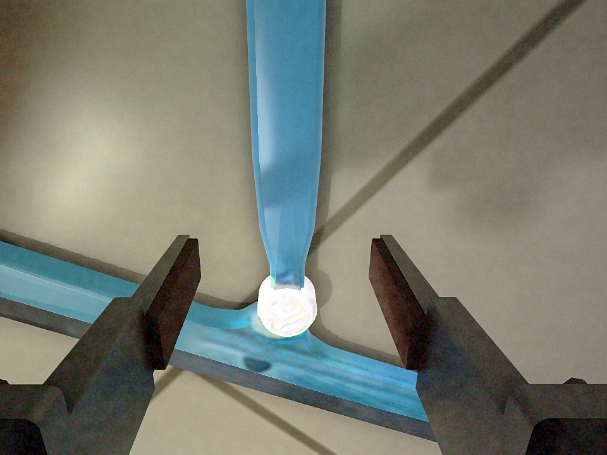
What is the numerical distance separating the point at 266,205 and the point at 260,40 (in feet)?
0.207

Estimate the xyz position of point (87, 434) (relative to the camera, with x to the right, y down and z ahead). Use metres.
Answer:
(-0.034, 0.033, 0.064)

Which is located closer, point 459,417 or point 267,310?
point 459,417

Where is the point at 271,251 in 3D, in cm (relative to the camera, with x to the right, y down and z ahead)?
(-1.4, 1.0, 18.1)

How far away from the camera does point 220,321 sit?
0.199 meters

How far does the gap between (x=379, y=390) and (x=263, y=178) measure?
131mm

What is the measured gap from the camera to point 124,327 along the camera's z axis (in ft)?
0.258

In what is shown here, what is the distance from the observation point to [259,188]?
0.556ft

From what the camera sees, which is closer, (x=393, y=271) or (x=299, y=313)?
(x=393, y=271)

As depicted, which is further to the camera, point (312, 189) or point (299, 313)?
point (299, 313)

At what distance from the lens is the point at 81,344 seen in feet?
0.239

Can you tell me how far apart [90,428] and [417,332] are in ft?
0.223

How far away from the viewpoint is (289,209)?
6.81 inches

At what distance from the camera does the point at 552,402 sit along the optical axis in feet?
0.184

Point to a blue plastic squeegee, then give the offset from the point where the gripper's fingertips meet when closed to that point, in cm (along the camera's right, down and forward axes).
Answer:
(224, 337), offset (-3.2, 4.4, 6.2)

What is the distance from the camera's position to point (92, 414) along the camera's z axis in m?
0.065

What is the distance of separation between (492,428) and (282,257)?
12.6 cm

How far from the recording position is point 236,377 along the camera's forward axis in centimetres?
21.8
